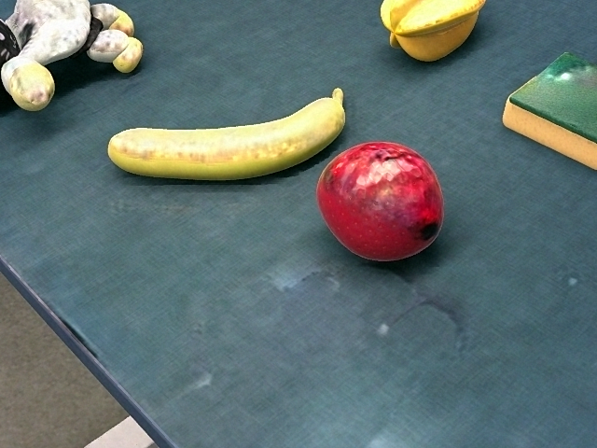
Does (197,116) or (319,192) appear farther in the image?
(197,116)

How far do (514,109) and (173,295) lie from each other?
28.4cm

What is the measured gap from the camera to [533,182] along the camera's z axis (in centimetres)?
72.5

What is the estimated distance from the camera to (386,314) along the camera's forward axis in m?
0.651

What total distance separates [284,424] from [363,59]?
0.378m

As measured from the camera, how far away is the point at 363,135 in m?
0.792

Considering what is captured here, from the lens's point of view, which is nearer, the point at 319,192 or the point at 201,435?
the point at 201,435

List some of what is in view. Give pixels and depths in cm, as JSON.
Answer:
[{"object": "yellow banana", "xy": [199, 152], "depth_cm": 75.4}, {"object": "dark red fruit", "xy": [395, 224], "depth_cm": 64.1}]

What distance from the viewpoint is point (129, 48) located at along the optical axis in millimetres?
892

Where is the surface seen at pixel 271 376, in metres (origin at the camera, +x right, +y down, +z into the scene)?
(-0.016, 0.092, 0.626)

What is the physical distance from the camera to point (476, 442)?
1.870ft

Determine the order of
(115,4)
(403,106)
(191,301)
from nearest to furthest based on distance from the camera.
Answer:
(191,301) < (403,106) < (115,4)

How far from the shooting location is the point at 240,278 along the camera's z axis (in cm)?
69.4

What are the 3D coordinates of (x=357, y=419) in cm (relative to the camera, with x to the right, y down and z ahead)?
(3.4, 11.2, 59.3)

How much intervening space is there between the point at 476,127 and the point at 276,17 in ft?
0.827

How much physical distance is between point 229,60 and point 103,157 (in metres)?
0.153

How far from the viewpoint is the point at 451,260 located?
67.8cm

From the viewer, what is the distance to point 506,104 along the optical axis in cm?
76.9
